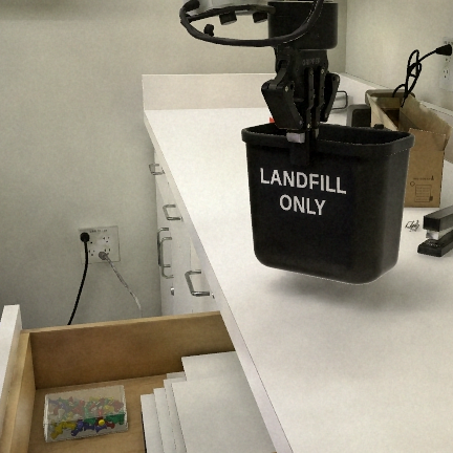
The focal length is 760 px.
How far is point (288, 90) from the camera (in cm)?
77.9
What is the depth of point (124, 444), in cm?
89.5
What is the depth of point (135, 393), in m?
1.005
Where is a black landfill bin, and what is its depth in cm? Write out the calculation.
Position in the image: (337, 216)
Opposite edges: (249, 201), (403, 204)
Span in pixels = sqrt((403 - 249)**2 + (204 - 201)**2) = 154 px
Real span ~ 18.2 cm
Depth = focal length * real span / span in pixels = 760 * 18.2 / 154 = 89.8 cm
